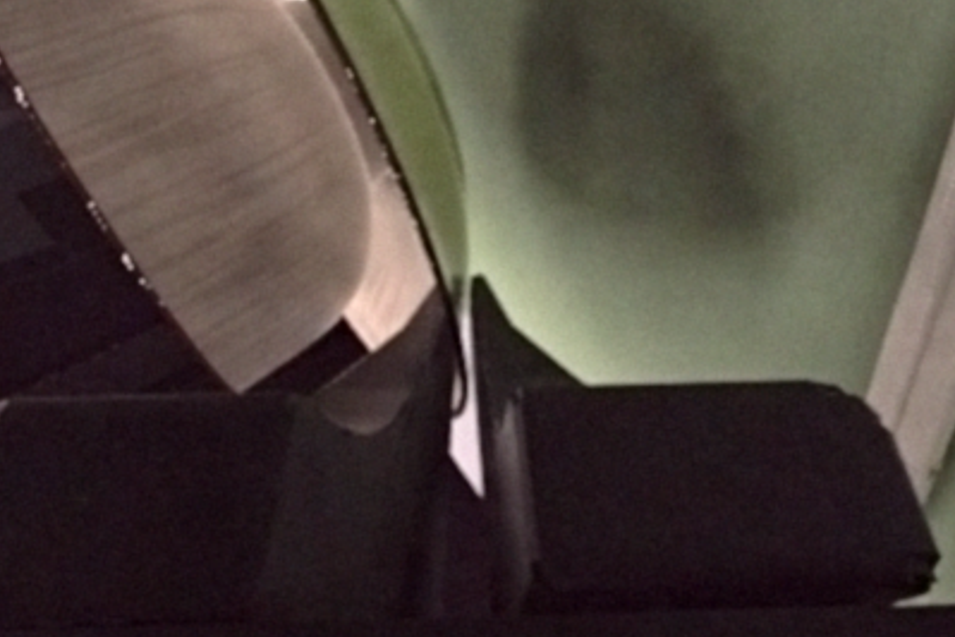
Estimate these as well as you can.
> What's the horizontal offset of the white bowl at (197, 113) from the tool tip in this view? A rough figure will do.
0.05 m to the left
